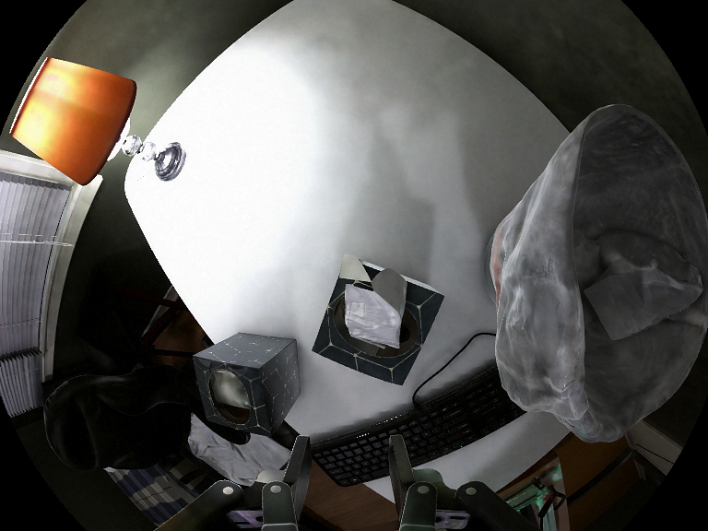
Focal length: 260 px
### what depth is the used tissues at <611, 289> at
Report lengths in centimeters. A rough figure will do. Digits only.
17

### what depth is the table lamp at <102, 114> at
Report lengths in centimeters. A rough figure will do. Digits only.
19

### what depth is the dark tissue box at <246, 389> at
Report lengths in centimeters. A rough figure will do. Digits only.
29

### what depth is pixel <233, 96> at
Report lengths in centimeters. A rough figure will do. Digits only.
43

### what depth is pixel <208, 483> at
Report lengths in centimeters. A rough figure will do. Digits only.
89

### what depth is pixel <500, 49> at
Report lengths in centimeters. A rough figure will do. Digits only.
33

